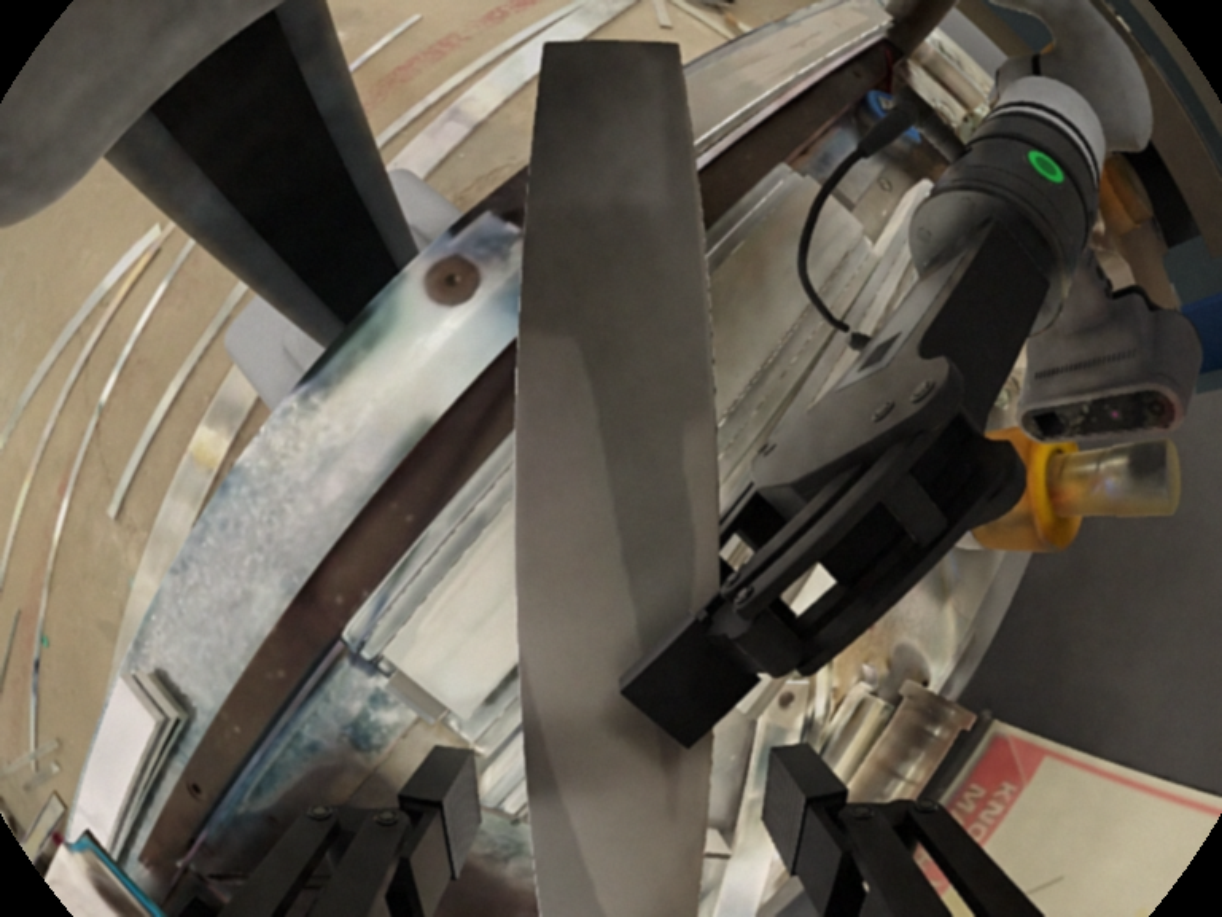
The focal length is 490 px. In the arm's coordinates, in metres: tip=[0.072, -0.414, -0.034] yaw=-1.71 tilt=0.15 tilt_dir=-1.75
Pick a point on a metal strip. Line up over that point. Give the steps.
Metal strip: at (739, 77)
Going straight down, the gripper lands at: (615, 774)
Error right in the image ≈ 0.101 m
Error up in the image ≈ 0.327 m
Image right, in the arm's axes = (cos(yaw), sin(yaw)) = (cos(-1.71), sin(-1.71)) = (-0.139, -0.990)
Image up, in the arm's axes = (-sin(yaw), cos(yaw)) = (0.990, -0.139)
Move = error right × image right + error up × image up = 0.101 × (-0.139, -0.990) + 0.327 × (0.990, -0.139) = (0.310, -0.145) m
New position = tip + move = (0.072, -0.414) + (0.310, -0.145) = (0.382, -0.559) m
Length of the move = √(0.310² + (-0.145)²) = 0.342 m
Lined up before the move (within 0.02 m)? 0.342 ≥ 0.02, so no
